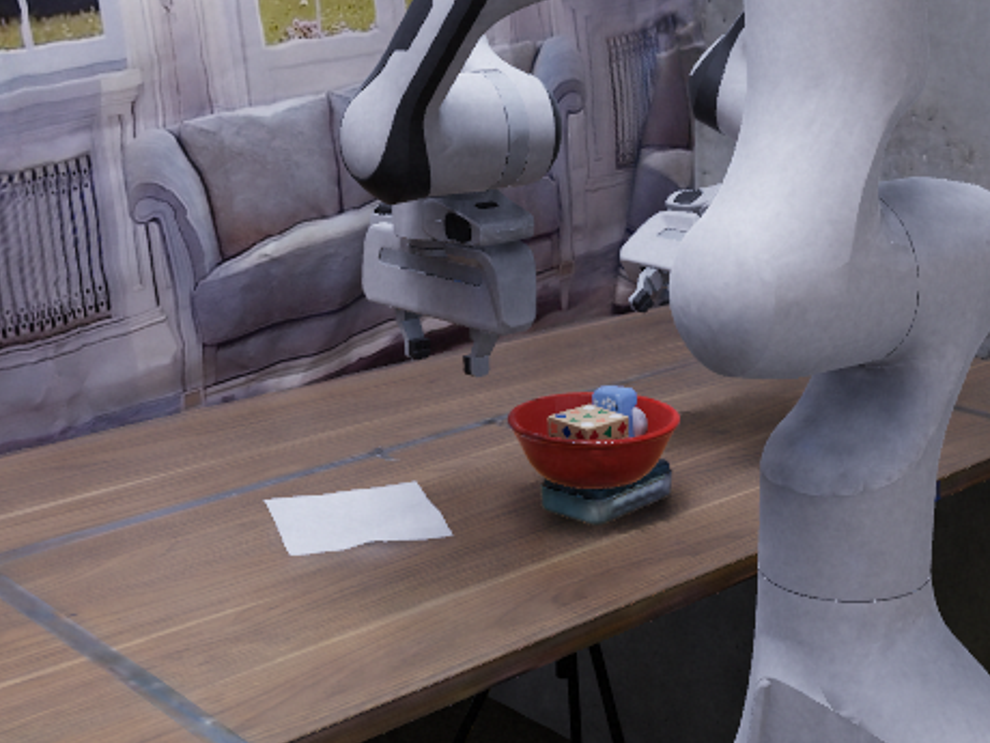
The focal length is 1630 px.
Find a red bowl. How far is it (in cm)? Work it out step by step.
Location: (541, 449)
Edge pixels: (519, 440), (669, 440)
Size in pixels = 669 − 519 = 150 px
True size ≈ 14.1 cm
Depth = focal length × true size / size in pixels = 1630 × 14.1 / 150 = 153.2 cm
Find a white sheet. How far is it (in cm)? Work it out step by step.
Location: (336, 528)
Edge pixels: (277, 528), (436, 508)
Size in pixels = √((436 − 277)² + (528 − 508)²) = 160 px
True size ≈ 15.0 cm
Depth = focal length × true size / size in pixels = 1630 × 15.0 / 160 = 152.8 cm
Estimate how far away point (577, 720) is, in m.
2.70
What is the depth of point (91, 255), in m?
1.78
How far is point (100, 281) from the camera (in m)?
1.79
